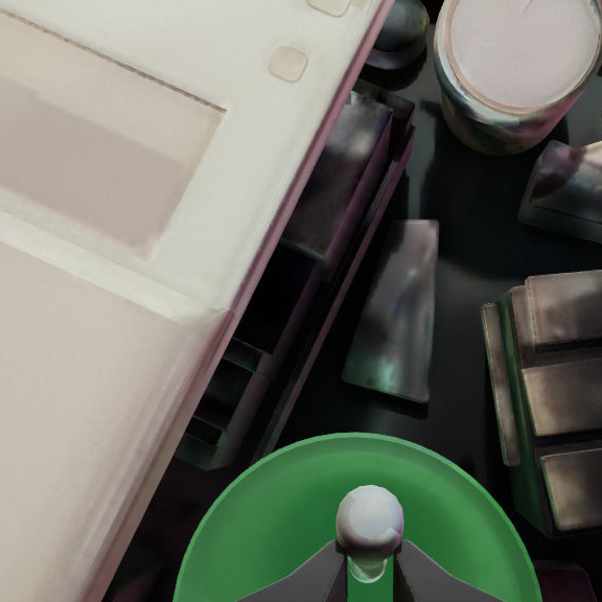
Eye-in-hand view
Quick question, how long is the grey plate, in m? around 0.064 m
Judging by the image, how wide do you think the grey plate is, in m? Close to 0.026 m.
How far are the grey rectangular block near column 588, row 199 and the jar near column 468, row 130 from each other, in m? Just about 0.050 m.
